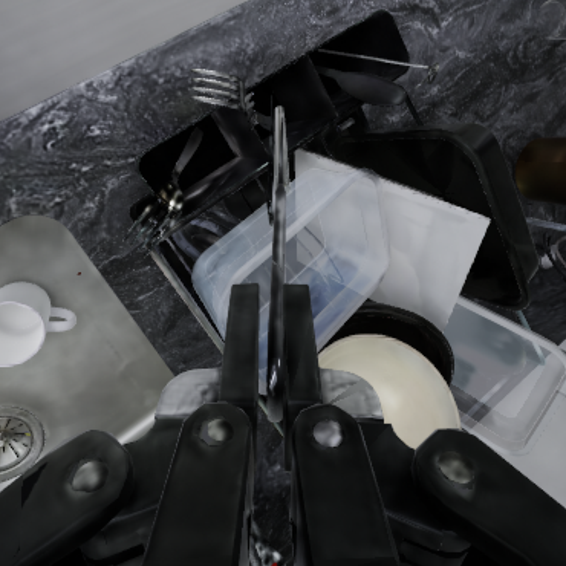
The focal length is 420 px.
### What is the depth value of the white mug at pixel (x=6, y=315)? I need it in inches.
21.8 in

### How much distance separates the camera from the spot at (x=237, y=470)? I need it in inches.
2.7 in

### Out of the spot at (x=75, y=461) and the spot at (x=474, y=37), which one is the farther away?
the spot at (x=474, y=37)

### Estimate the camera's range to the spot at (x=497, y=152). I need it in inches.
12.6 in

